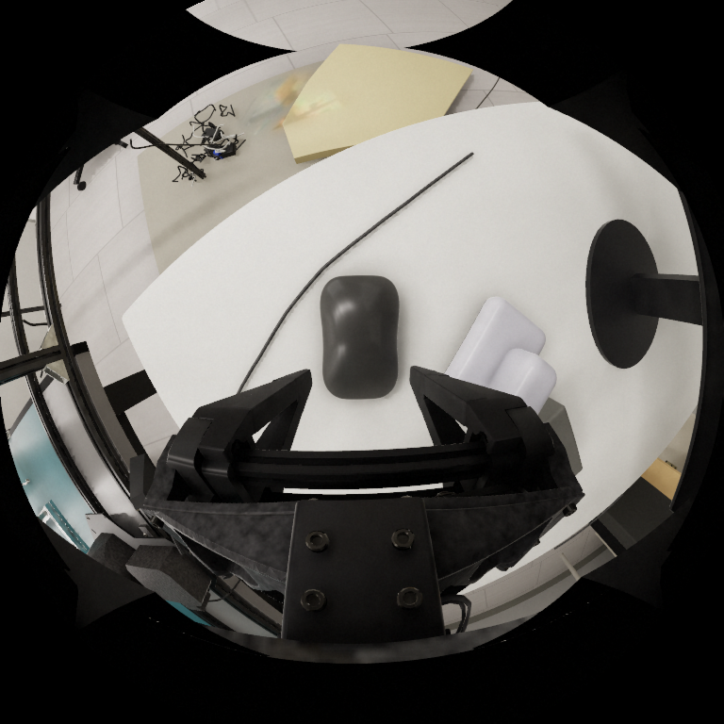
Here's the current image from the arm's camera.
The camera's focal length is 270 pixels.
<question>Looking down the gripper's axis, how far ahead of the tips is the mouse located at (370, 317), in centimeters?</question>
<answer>4.7</answer>
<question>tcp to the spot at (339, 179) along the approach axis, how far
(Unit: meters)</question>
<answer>0.122</answer>
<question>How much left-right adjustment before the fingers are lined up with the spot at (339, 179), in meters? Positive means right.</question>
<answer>-0.015</answer>
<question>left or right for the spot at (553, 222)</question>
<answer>right</answer>
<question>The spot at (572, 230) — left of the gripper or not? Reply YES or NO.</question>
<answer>NO</answer>
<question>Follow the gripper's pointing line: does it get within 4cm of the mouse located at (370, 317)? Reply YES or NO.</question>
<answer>YES</answer>
